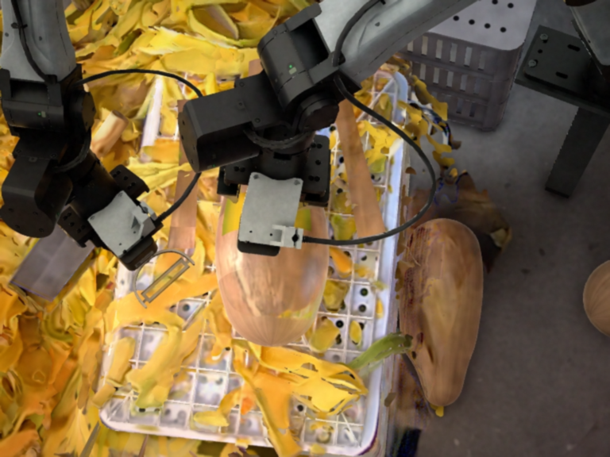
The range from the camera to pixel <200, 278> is 3.9 feet.
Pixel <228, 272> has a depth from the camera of 3.5 feet.
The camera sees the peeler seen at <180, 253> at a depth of 3.8 feet.
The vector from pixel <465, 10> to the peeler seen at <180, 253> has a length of 1.6 feet.
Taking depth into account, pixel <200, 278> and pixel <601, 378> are 2.0 feet apart.
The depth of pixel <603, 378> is 4.4 feet.
